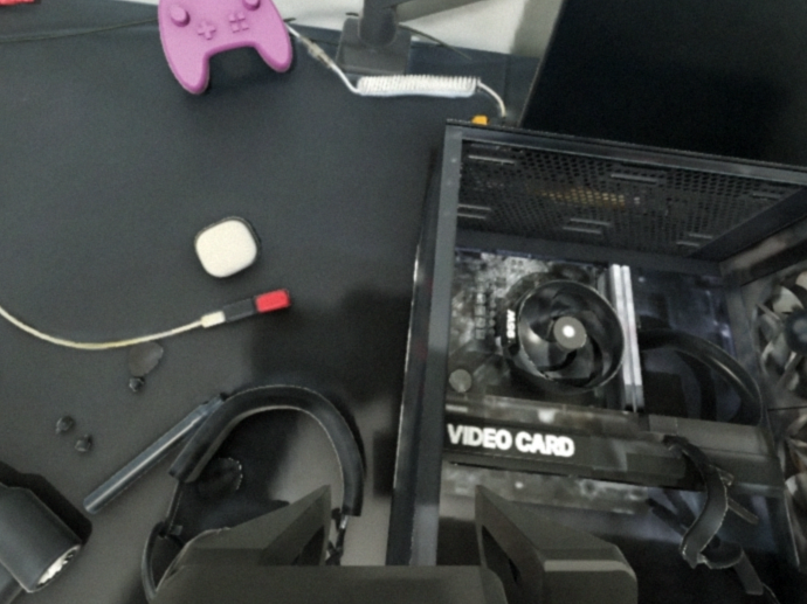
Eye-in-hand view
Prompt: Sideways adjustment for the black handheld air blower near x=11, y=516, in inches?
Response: left: 11.9 inches

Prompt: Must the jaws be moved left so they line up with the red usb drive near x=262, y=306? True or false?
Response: true

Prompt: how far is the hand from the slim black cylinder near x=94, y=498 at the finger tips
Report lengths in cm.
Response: approx. 35.1 centimetres

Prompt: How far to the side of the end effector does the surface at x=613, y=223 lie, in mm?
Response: right: 209 millimetres

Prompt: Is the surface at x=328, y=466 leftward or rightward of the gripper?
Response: left

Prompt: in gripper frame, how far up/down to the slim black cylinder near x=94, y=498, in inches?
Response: down: 5.0 inches

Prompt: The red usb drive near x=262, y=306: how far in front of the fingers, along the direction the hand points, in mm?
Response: approx. 292 millimetres

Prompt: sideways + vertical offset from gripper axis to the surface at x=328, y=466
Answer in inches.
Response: left: 2.7 inches and down: 4.8 inches

